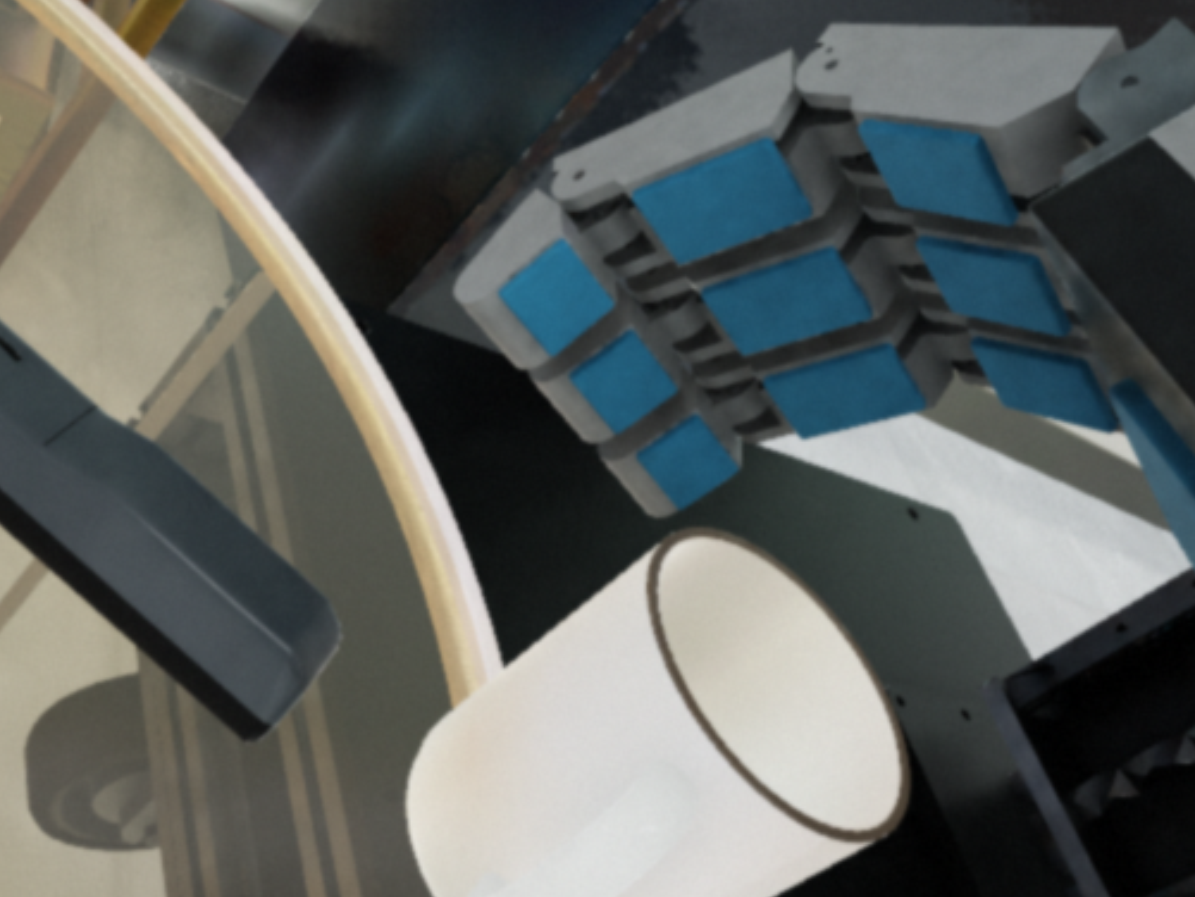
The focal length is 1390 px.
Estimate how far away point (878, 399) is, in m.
0.326
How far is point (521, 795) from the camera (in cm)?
31.2
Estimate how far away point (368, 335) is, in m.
0.643
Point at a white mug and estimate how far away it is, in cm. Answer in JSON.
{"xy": [540, 829], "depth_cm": 30.9}
